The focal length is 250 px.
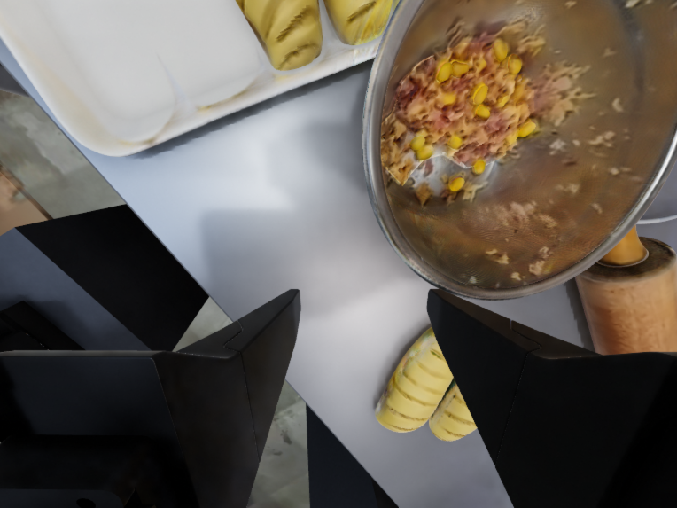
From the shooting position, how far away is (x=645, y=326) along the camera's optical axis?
0.707ft

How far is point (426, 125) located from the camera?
18.0 centimetres

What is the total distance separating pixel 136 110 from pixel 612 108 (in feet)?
0.922

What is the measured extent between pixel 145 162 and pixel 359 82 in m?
0.154

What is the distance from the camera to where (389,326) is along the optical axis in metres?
0.243

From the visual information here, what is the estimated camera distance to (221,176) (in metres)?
0.180

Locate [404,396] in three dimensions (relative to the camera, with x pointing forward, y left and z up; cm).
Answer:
(23.2, -6.0, -13.0)

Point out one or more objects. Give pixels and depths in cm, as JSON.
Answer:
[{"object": "pastry", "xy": [404, 410], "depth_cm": 23.4}]

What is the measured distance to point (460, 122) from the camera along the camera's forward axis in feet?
0.590

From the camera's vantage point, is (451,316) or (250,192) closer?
(451,316)

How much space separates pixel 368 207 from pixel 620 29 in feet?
0.518

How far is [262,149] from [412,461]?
0.384 meters

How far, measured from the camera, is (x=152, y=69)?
0.152 meters

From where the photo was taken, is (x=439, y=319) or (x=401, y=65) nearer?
(x=439, y=319)

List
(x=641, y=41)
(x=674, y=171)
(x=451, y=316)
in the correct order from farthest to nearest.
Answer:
(x=674, y=171) → (x=641, y=41) → (x=451, y=316)

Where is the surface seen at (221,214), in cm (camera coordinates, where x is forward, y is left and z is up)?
(18.8, 8.6, 2.9)

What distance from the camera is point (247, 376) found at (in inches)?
2.40

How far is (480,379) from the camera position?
0.238 ft
